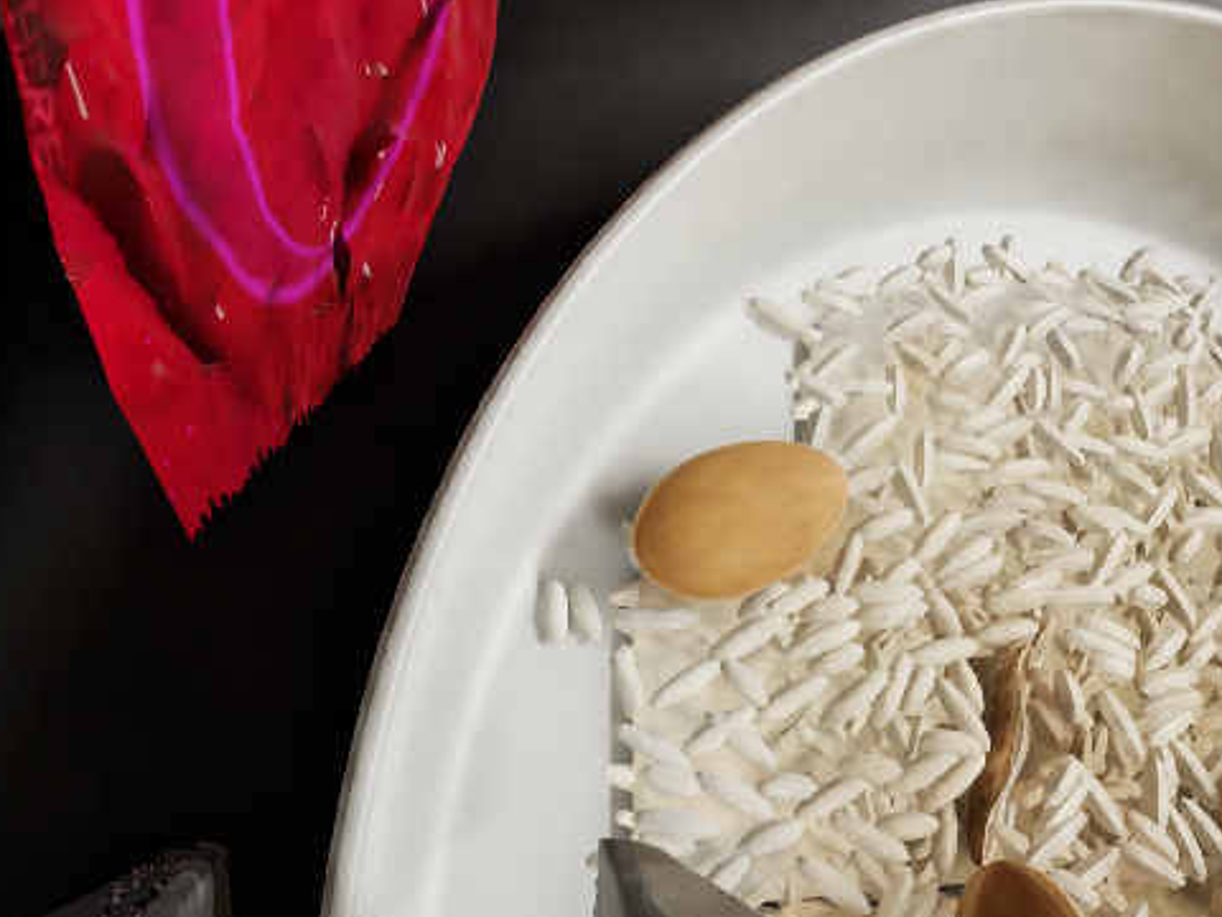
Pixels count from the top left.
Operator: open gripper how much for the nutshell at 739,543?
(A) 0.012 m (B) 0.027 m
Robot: A
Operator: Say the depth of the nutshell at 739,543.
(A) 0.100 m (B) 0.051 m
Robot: A
